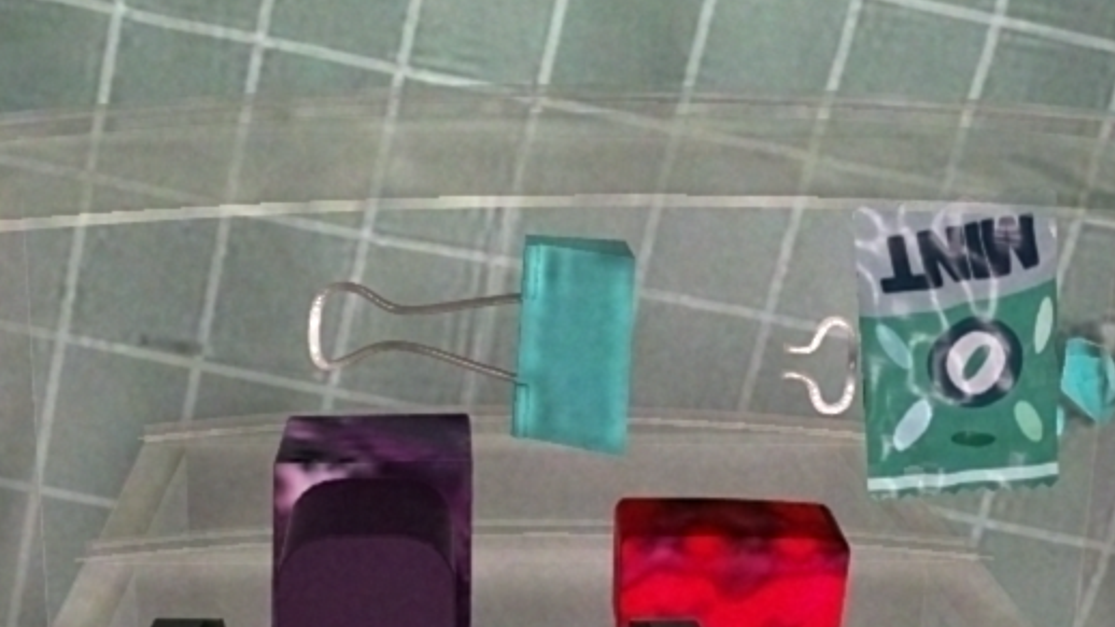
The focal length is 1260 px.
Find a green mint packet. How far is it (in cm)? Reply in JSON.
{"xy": [961, 380], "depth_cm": 21.0}
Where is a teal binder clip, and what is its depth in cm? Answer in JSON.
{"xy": [560, 322], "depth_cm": 20.9}
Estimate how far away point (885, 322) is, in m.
0.210
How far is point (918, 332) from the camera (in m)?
0.209
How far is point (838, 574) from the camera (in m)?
0.209
